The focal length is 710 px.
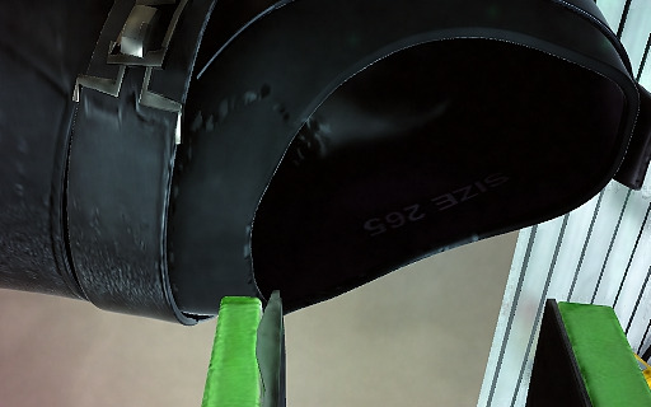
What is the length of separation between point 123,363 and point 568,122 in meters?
0.185

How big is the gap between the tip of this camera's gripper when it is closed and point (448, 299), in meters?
0.241

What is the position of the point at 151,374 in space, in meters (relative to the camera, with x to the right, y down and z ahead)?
(-0.069, 0.068, 0.284)

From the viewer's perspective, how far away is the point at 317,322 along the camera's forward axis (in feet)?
1.000

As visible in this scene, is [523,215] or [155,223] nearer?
[155,223]

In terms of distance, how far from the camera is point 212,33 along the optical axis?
5.45 inches

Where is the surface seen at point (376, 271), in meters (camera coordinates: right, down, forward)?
(0.013, 0.017, 0.173)

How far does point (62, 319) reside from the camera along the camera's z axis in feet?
0.830

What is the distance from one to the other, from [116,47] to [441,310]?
235 mm

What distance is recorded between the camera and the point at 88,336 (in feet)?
0.857

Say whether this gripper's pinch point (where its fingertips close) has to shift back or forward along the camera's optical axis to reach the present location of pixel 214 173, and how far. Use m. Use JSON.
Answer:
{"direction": "forward", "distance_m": 0.038}

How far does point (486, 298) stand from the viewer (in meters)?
0.342

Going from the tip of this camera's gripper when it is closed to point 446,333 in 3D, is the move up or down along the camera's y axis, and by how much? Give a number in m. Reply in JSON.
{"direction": "down", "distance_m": 0.043}

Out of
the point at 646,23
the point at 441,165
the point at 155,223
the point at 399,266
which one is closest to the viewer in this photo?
the point at 155,223

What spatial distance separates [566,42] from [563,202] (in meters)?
0.040

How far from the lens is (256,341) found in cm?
8.0

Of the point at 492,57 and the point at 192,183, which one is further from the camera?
the point at 492,57

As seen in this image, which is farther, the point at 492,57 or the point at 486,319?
the point at 486,319

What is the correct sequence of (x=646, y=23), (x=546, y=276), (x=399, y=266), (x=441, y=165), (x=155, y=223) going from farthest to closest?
(x=546, y=276), (x=646, y=23), (x=441, y=165), (x=399, y=266), (x=155, y=223)

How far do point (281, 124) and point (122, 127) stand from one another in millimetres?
30

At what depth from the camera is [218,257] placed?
137 mm

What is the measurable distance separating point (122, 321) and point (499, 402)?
1.592 ft

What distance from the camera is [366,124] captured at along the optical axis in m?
0.210

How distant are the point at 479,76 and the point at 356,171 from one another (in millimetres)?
49

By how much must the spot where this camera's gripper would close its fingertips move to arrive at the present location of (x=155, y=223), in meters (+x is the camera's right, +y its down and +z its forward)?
(-0.043, -0.017, 0.038)

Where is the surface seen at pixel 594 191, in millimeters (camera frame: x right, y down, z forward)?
(65, -3, 173)

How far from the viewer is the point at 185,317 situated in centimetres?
15.3
